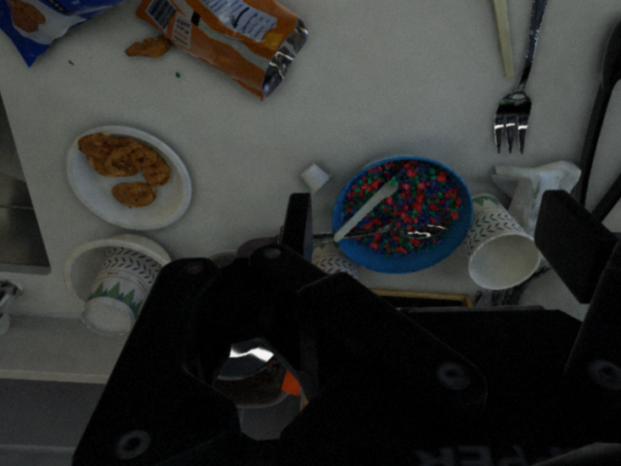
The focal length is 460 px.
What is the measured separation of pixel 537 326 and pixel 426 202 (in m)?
0.51

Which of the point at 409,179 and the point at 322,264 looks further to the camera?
the point at 322,264

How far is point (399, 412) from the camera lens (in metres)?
0.08

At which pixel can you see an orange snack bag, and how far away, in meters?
[217,31], 0.441 meters

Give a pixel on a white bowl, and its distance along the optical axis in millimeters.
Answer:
(79, 279), 668 millimeters

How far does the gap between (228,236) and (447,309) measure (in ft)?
1.94

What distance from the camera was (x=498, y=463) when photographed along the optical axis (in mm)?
67

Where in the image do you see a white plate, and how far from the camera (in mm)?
(177, 193), 627 mm

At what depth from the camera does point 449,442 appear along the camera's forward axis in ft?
0.23

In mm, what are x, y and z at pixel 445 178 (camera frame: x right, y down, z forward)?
(164, -67, 549)

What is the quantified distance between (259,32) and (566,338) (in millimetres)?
416

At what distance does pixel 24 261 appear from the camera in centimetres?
75.1

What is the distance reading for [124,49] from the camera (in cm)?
52.7

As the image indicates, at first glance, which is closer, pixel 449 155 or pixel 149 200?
pixel 449 155

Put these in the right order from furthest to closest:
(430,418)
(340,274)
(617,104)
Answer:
(617,104) → (340,274) → (430,418)

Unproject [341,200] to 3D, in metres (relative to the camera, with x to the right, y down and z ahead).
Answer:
(0.039, -0.041, 0.572)

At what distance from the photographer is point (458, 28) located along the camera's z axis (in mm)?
495

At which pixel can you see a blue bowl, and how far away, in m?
[352,252], 0.609 m

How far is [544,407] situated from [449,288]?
2.208 feet

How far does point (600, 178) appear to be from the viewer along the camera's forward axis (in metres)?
0.59

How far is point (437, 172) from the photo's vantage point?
545 millimetres

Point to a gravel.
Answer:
(417, 202)
